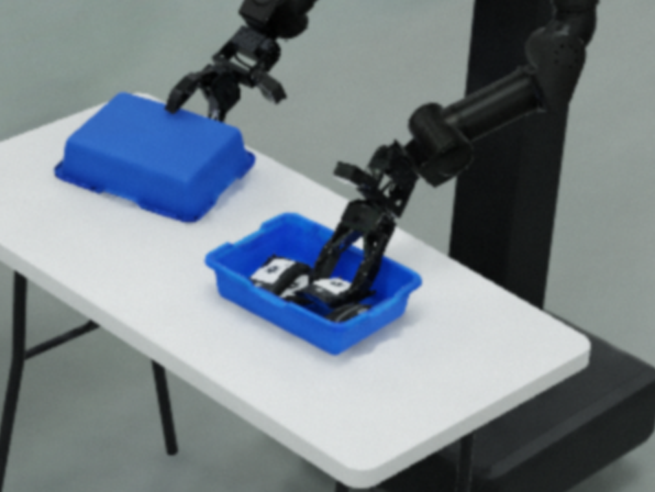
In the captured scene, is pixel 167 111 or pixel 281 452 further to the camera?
pixel 281 452

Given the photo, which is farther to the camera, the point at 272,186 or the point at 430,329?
the point at 272,186

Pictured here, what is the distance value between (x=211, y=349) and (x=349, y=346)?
0.231 meters

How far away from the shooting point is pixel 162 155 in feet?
14.517

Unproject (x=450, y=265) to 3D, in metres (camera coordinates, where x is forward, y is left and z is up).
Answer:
(4.327, -0.221, -0.035)

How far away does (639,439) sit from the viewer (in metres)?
5.042

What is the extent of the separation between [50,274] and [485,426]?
1038 millimetres

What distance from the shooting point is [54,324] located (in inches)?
216.03

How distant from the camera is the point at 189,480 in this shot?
16.452 ft

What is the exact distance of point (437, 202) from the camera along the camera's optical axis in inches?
239.09

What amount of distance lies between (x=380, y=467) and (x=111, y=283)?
67.6cm

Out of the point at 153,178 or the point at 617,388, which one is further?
the point at 617,388

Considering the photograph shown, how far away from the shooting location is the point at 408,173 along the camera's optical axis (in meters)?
4.185

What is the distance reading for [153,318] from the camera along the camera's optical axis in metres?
4.119

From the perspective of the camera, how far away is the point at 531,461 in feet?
15.574

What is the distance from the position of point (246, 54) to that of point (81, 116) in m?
0.356

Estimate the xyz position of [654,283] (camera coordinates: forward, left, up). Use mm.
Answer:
(5803, -788, -91)
